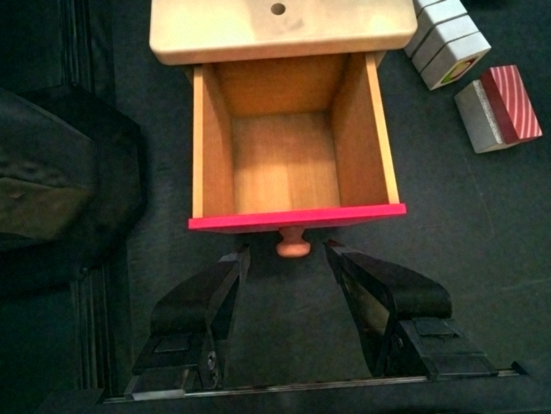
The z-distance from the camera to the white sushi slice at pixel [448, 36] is 190 mm.
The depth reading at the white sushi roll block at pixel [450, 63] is 192 mm.
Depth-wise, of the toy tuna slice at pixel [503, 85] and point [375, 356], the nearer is point [375, 356].
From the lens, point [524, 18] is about 237 mm away.
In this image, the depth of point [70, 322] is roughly 189 mm.
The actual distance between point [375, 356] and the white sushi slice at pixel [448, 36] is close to 282 mm.
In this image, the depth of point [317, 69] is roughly 150 mm.
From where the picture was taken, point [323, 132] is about 198 mm away.
